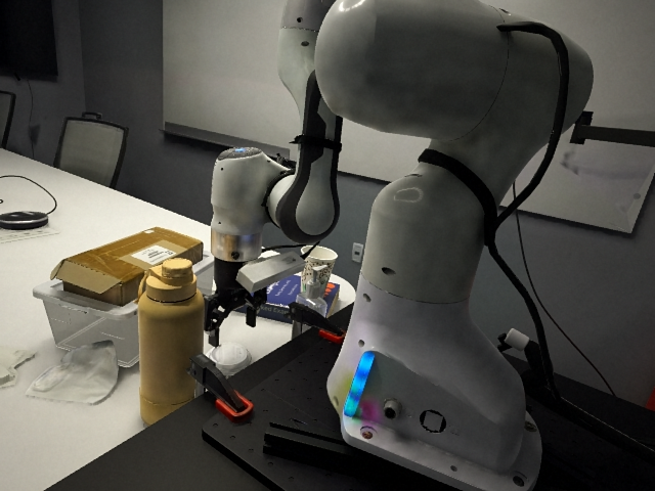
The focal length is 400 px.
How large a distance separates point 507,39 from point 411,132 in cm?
9.3

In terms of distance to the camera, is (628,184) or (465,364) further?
(628,184)

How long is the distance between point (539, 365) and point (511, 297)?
1.65 metres

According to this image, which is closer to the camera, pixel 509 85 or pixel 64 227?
pixel 509 85

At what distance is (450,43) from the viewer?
0.903ft

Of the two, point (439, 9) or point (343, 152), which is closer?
point (439, 9)

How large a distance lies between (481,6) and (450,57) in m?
0.06

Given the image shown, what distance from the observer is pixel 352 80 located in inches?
11.01

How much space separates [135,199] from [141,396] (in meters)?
1.38

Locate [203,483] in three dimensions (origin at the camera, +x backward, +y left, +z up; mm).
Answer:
(-367, 115, -220)

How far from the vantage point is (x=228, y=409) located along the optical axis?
43.0cm

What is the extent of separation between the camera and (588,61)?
13.43 inches

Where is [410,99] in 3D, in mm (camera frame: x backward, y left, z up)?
(-288, -61, 106)

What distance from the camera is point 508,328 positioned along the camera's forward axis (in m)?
1.99

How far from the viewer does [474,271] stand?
1.197ft

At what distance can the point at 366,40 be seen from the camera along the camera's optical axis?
265 millimetres

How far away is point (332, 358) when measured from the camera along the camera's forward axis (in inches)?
22.26

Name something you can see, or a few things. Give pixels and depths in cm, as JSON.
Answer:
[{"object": "round microphone", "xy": [28, 223], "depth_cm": 126.6}, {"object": "white napkin", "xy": [83, 373], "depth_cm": 68.5}, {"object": "storage box", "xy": [57, 296], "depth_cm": 68.8}, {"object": "brown cardboard box", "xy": [123, 279], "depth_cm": 68.3}]
